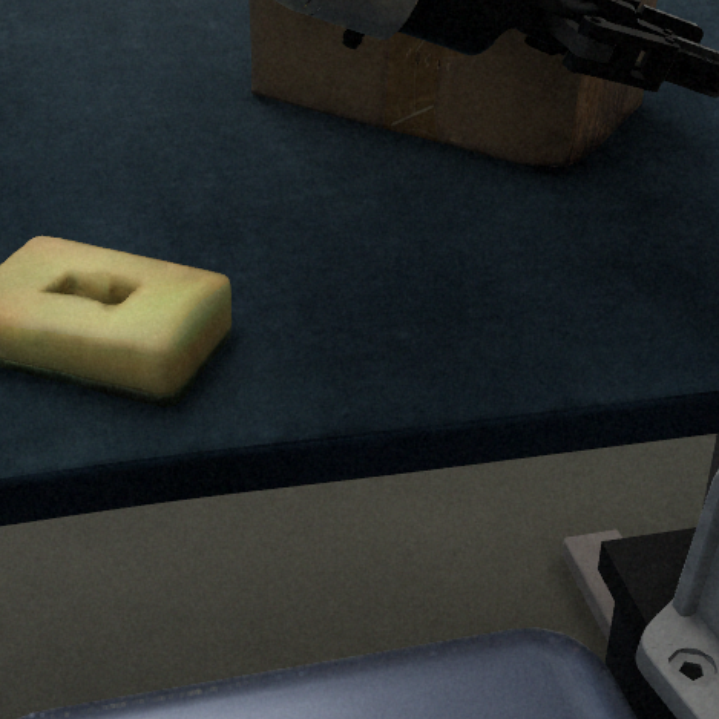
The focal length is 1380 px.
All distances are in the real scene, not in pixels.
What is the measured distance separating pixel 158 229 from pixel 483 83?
0.22 metres

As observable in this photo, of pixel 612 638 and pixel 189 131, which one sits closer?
pixel 612 638

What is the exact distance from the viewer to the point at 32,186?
0.81m

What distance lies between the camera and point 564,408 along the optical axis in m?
0.64

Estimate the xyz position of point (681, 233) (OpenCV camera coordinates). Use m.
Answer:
(0.183, -0.071, 0.781)

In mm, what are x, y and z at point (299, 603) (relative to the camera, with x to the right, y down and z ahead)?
(-68, 276, 1586)

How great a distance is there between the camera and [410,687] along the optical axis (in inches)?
18.27

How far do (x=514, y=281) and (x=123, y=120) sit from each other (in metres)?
0.30

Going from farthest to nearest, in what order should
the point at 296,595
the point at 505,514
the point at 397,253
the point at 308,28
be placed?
the point at 505,514 → the point at 296,595 → the point at 308,28 → the point at 397,253

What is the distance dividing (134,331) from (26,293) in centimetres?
6.7

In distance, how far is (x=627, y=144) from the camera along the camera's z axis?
874mm

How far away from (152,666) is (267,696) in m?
1.08

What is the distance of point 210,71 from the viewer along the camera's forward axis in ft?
3.14

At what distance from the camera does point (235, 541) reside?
5.470 ft

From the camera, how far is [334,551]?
165.7cm

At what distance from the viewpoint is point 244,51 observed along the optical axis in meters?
0.99

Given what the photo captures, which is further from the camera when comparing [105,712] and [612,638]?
[612,638]
